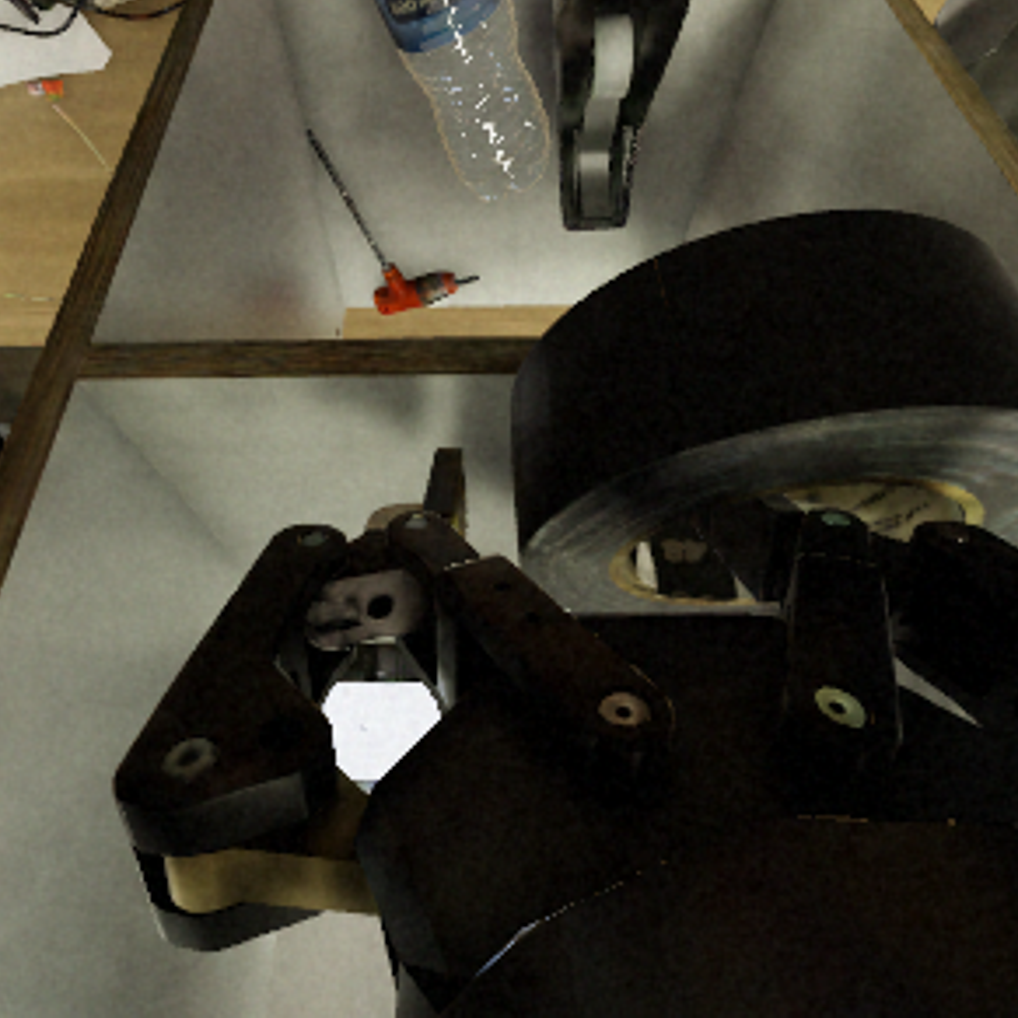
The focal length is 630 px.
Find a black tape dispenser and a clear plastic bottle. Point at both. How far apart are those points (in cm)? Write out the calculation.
Black tape dispenser: pixel (603, 82), depth ≈ 33.6 cm
Clear plastic bottle: pixel (505, 141), depth ≈ 36.8 cm
Gap in the image plane ≈ 5.2 cm
Depth gap = 36.8 − 33.6 = 3.2 cm
Distance = √(gap in the image plane² + depth gap²) = √(5.2² + 3.2²) = 6.1 cm
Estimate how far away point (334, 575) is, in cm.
11.3
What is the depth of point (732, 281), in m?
0.122
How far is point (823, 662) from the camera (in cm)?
7.9
